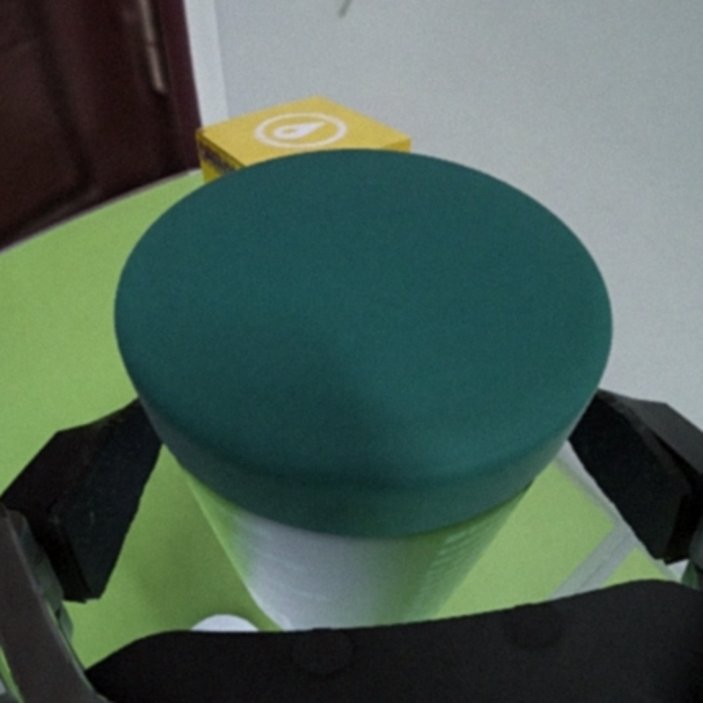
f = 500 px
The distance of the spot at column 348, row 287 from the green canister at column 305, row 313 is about 0.4 inches.
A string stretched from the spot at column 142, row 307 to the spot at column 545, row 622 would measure 3.2 inches.
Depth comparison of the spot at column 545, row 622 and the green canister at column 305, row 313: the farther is the green canister at column 305, row 313.
